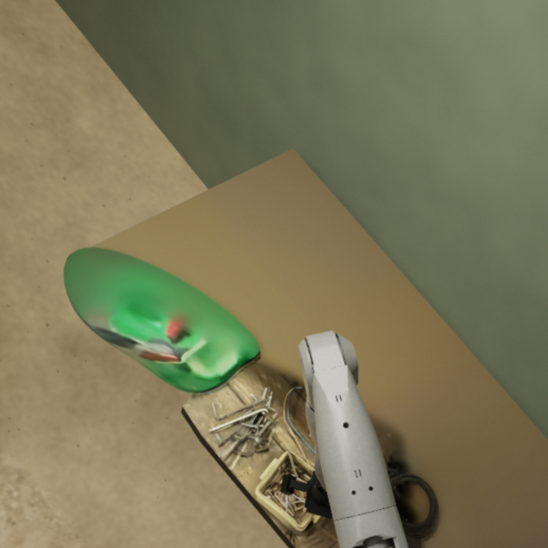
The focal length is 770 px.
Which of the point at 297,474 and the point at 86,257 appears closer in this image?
the point at 297,474

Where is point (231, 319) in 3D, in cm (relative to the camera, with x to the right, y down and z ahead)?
(-12.2, 13.2, 223.9)

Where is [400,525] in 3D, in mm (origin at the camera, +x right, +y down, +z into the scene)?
(219, 433, 1338)

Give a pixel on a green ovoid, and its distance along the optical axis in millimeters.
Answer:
(134, 303), 2165 millimeters

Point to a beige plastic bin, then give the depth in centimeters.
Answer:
(262, 500), 202.3 centimeters

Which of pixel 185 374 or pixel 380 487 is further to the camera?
pixel 185 374

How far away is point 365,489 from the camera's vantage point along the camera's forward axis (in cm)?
133.1

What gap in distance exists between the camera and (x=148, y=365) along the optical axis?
213.9 cm

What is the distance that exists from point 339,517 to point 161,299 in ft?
3.305

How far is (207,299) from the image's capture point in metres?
2.259

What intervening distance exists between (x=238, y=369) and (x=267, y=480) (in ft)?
1.060

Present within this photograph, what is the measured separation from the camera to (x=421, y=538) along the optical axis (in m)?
2.062

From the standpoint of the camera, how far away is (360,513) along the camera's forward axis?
132.1cm

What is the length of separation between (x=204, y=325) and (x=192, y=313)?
5.1 centimetres

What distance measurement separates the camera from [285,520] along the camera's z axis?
2012 mm

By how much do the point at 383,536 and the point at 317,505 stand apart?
0.594 meters

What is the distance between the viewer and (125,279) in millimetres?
2199

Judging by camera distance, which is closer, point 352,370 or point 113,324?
point 352,370

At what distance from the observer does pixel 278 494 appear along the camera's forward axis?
80.83 inches
